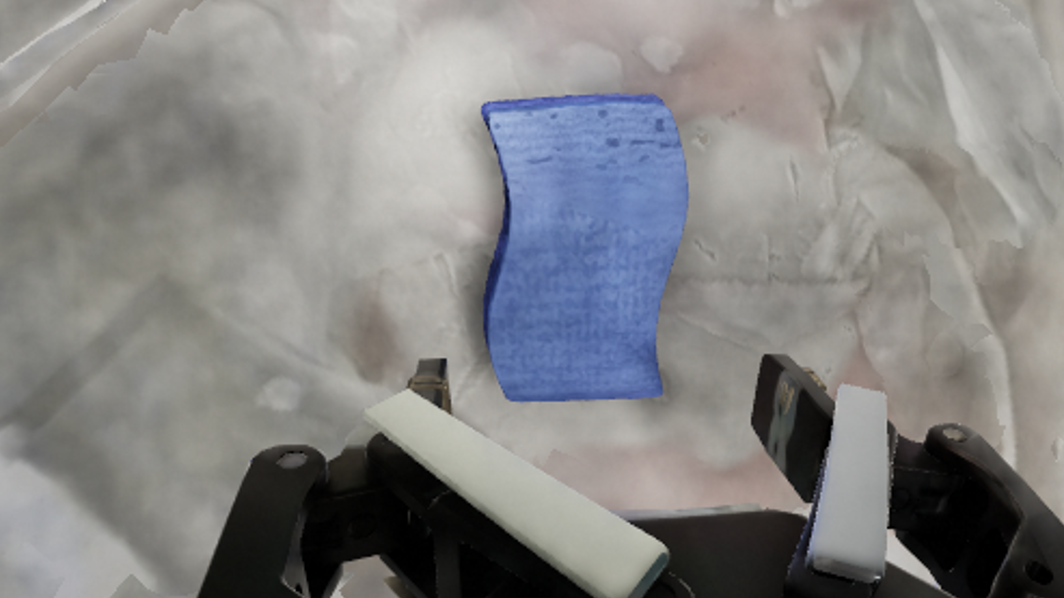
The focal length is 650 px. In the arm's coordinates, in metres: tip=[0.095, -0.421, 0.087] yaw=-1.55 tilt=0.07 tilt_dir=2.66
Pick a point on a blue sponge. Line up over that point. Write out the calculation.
Blue sponge: pixel (566, 223)
Spot straight below the gripper: (577, 289)
Error right in the picture ≈ -0.004 m
Error up in the picture ≈ 0.024 m
Picture right, in the arm's axes = (cos(yaw), sin(yaw)) = (cos(-1.55), sin(-1.55)) = (0.021, -1.000)
Picture up, in the arm's axes = (-sin(yaw), cos(yaw)) = (1.000, 0.021)
Move = error right · picture right + error up · picture up = -0.004 · (0.021, -1.000) + 0.024 · (1.000, 0.021) = (0.024, 0.005) m
New position = tip + move = (0.095, -0.421) + (0.024, 0.005) = (0.119, -0.416) m
Distance to move = √(0.024² + 0.005²) = 0.025 m
Lined up before the move (within 0.02 m)? 0.025 ≥ 0.02, so no
